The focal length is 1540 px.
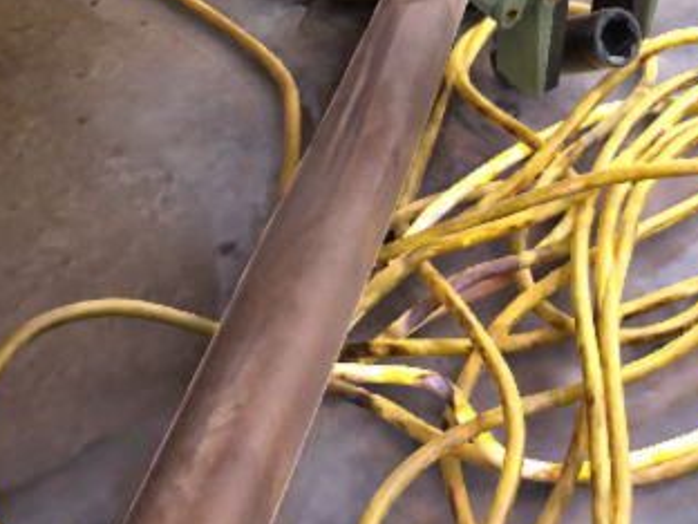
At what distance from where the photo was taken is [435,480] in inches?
19.75

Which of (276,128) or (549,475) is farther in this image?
(276,128)

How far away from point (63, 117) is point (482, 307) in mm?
213

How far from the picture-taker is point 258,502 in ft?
1.426

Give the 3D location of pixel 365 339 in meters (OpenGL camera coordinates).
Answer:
(0.006, -0.027, -0.548)

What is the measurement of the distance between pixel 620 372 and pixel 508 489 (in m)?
0.063

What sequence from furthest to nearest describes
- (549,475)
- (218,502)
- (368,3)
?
(368,3)
(549,475)
(218,502)

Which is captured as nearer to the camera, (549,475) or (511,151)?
(549,475)

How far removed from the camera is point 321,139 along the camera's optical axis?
0.547 m

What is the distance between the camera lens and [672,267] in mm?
550

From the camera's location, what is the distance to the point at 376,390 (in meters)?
0.531

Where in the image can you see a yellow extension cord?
(598, 419)

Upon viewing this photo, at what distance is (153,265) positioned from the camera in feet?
1.934

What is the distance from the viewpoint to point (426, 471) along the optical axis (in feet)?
1.656

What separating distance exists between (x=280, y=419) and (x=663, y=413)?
0.445 feet

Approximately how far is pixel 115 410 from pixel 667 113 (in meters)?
0.228

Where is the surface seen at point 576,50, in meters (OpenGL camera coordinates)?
(0.085, 0.079, -0.570)

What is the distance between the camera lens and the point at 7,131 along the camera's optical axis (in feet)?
2.156
